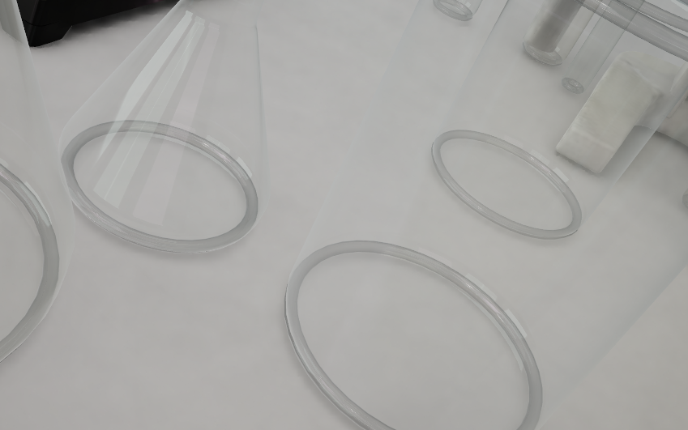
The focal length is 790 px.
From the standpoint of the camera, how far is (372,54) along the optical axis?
1.017ft

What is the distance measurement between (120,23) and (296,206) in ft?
0.305

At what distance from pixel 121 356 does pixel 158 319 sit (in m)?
0.013

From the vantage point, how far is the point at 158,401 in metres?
0.147

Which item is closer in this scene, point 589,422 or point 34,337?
point 34,337

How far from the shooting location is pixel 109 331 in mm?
155

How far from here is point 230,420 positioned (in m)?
0.150

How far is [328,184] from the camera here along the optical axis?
0.226 meters

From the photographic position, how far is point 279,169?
22.2 cm

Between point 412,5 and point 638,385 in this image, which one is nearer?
point 638,385

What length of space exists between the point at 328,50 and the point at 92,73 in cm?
10.2

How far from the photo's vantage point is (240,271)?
0.183 m

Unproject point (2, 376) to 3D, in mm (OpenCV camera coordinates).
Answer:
(-60, 28, 138)

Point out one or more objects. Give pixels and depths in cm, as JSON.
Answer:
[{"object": "small flask", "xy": [184, 90], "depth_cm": 16.3}]

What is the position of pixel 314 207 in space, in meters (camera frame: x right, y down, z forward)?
(-0.008, -0.002, 0.214)

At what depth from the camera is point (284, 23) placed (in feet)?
0.986

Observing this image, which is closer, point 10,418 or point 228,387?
point 10,418

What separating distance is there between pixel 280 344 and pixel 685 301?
0.148m
